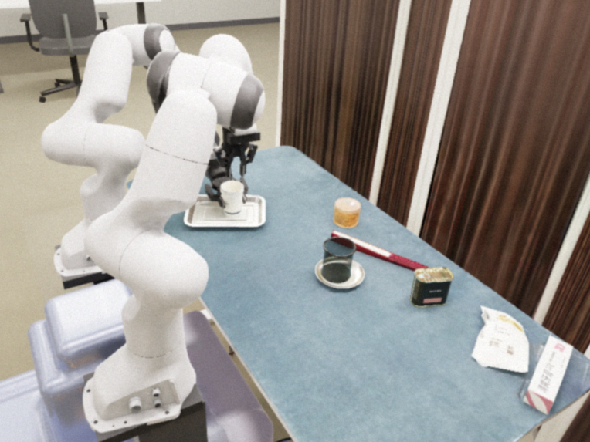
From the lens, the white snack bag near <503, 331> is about 1.2 metres away.
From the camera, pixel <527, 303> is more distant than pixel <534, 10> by 0.5 metres.
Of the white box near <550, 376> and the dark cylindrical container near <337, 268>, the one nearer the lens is the white box.
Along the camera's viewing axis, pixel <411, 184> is 1.8 metres out.
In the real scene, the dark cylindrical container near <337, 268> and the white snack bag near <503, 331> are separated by 0.4 metres, point to point.
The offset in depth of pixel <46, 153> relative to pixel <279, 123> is -1.2 metres.
